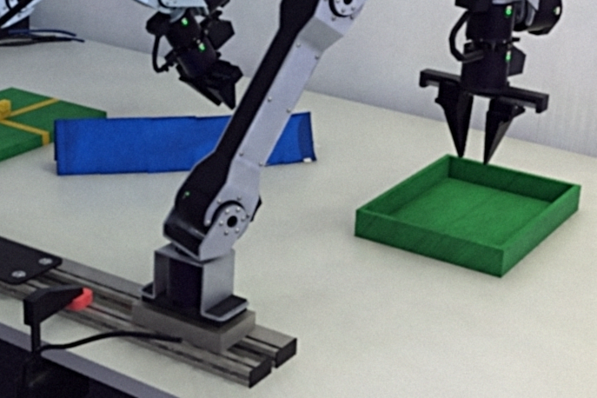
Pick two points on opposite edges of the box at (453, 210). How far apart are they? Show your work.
Actual size ≈ 23.5 cm
Edges: (381, 194), (550, 233)
Size in the image = √((550 − 381)² + (233 − 194)²) = 173 px
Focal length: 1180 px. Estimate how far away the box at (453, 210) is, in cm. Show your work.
Depth = focal length × actual size / size in the image = 1180 × 23.5 / 173 = 160.3 cm
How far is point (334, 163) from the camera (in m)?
1.860
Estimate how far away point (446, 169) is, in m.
1.795
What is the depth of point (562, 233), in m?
1.629
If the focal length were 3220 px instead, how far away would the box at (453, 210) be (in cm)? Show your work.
Depth = focal length × actual size / size in the image = 3220 × 23.5 / 173 = 437.4 cm
